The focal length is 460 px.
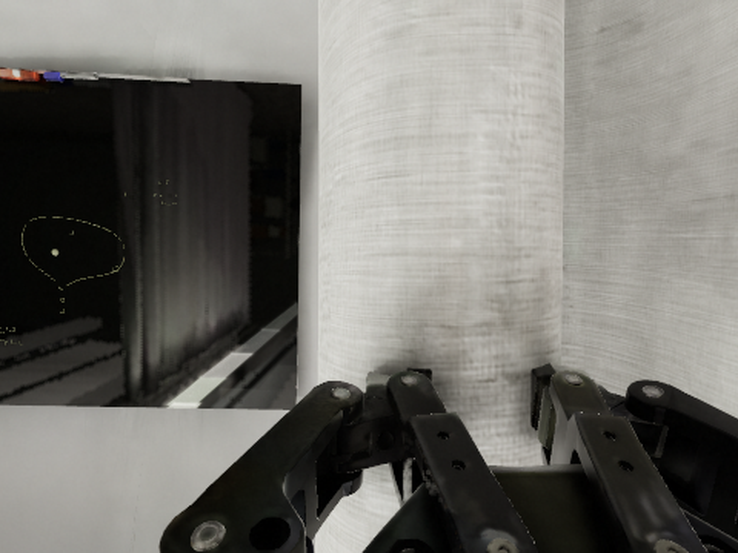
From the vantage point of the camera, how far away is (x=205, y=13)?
49.56 inches

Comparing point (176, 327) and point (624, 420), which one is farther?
point (176, 327)

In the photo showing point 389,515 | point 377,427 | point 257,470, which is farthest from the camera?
point 389,515

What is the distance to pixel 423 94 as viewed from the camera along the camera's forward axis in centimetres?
12.9

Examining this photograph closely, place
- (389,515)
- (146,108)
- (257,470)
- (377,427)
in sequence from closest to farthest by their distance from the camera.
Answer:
(257,470) → (377,427) → (389,515) → (146,108)

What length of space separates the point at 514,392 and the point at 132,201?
131.3cm

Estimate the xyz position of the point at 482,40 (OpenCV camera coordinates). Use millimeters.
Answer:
(32, -66, 127)

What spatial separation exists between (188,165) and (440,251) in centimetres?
123.9

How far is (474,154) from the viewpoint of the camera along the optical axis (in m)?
0.13

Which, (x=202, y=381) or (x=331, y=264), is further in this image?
(x=202, y=381)

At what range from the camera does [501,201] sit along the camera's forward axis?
13.0 cm

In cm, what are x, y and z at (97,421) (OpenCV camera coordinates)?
(-77.5, 41.5, 132.8)

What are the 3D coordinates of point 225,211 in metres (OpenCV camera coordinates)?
(-0.384, -0.175, 1.235)

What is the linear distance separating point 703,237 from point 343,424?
0.15 meters

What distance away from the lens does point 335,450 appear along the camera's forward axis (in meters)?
0.12

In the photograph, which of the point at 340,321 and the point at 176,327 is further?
the point at 176,327

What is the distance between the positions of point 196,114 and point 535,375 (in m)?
1.28

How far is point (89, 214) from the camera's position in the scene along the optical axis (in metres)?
1.24

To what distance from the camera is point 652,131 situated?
7.72 inches

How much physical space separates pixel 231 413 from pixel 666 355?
1.31 m

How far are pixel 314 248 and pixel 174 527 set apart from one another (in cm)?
122.8

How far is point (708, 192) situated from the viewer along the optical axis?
16.7 cm

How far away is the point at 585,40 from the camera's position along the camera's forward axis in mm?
223
